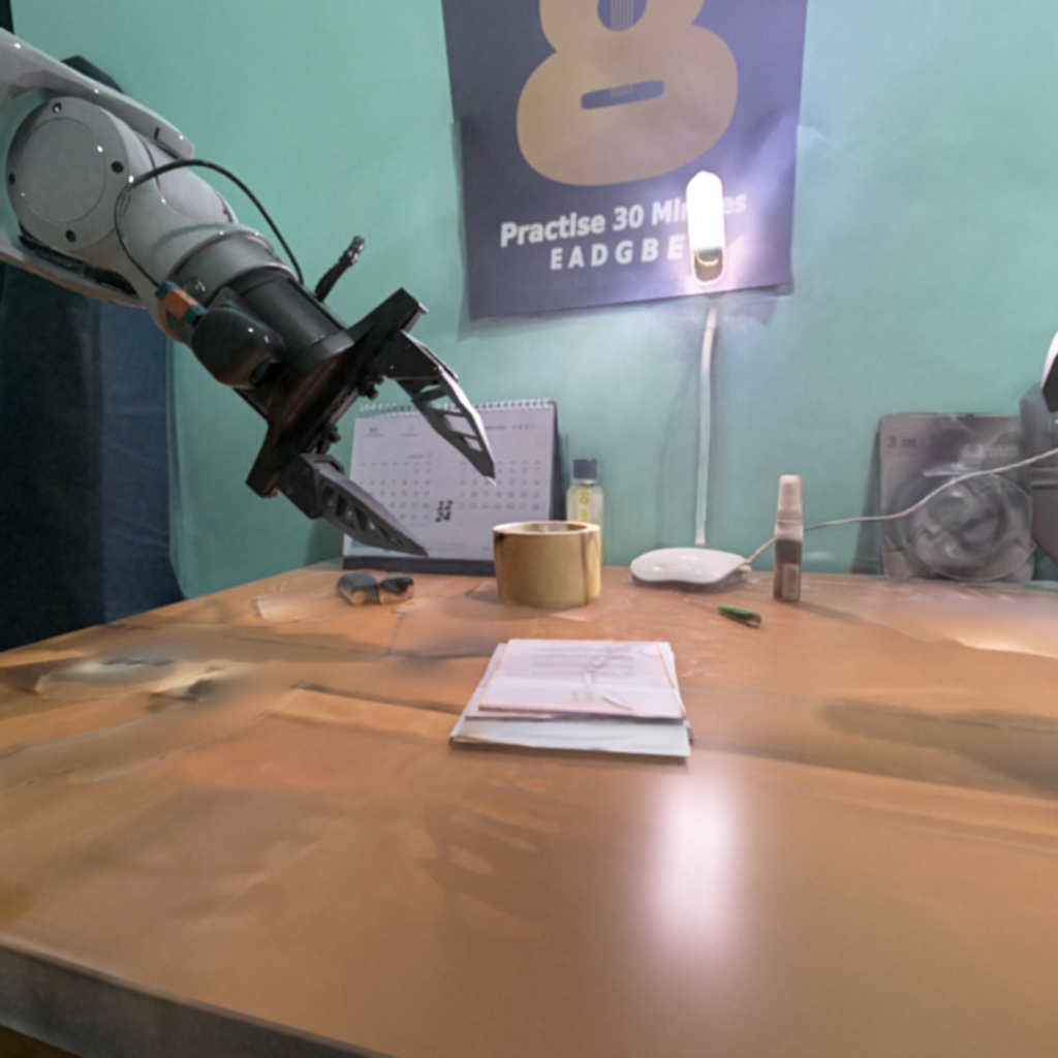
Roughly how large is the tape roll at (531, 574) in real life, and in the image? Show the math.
Real size ~ 9.3 cm
Edges: (495, 565), (600, 565)
Size in pixels = 600 - 495 = 105 px
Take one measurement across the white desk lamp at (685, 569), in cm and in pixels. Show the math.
Real size ~ 11.6 cm
Edges: (630, 569), (751, 569)
Size in pixels = 751 - 630 = 121 px
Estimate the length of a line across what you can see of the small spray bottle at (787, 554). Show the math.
Real size ~ 7.0 cm
Edges: (786, 602), (789, 520)
Size in pixels = sqrt((789 - 786)**2 + (602 - 520)**2) = 82 px
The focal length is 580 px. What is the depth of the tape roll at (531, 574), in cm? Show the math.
Distance = focal length * real size / size in pixels = 580 * 9.3 / 105 = 51.4 cm
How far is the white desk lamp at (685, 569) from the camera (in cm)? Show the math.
Distance = focal length * real size / size in pixels = 580 * 11.6 / 121 = 55.6 cm
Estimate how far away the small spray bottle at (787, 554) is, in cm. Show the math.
Distance = focal length * real size / size in pixels = 580 * 7.0 / 82 = 49.5 cm
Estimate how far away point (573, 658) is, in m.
0.345
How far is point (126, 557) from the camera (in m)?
0.707
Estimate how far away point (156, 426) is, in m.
0.763
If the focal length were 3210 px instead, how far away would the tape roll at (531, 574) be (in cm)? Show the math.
Distance = focal length * real size / size in pixels = 3210 * 9.3 / 105 = 284.3 cm
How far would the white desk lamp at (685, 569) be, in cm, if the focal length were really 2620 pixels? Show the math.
Distance = focal length * real size / size in pixels = 2620 * 11.6 / 121 = 251.2 cm
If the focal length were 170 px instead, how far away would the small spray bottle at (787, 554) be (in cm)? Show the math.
Distance = focal length * real size / size in pixels = 170 * 7.0 / 82 = 14.5 cm
